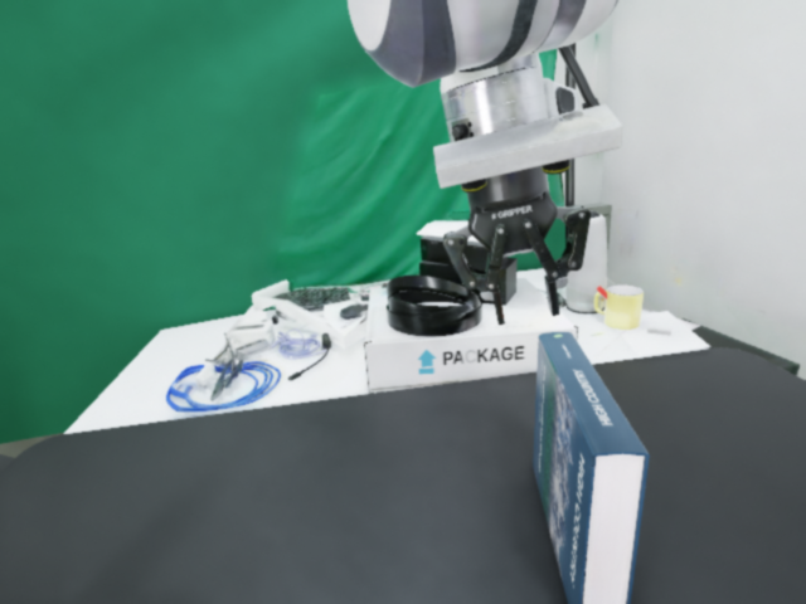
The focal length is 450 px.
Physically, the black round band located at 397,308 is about twenty centimetres in length.
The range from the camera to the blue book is thirty-eight centimetres.
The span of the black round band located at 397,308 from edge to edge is twelve centimetres.
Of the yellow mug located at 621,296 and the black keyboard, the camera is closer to the yellow mug.
